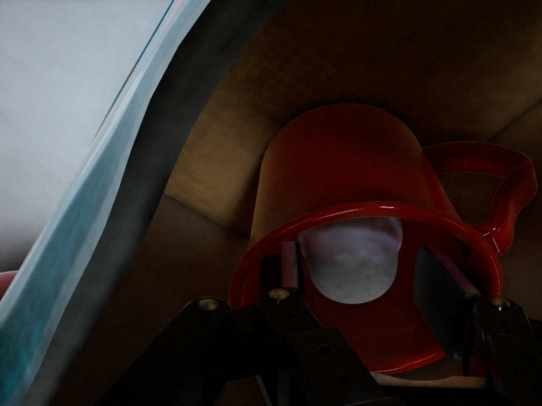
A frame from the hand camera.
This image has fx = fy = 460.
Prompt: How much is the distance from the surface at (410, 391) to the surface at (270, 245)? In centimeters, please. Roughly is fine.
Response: About 6 cm.

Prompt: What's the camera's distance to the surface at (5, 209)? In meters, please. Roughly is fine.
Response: Maybe 0.24 m.

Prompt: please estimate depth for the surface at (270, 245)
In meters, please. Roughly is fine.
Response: About 0.14 m.

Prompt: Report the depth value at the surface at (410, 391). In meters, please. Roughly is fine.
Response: Estimated at 0.09 m.

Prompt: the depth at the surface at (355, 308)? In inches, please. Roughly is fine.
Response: I'd say 8 in.

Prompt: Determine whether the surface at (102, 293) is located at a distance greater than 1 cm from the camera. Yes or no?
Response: Yes

